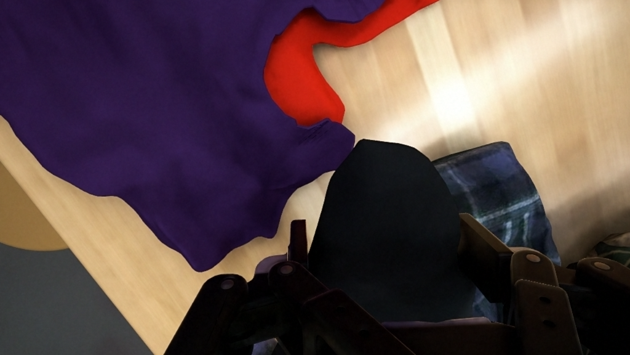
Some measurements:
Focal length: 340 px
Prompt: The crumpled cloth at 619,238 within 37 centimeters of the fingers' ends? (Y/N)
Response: Y

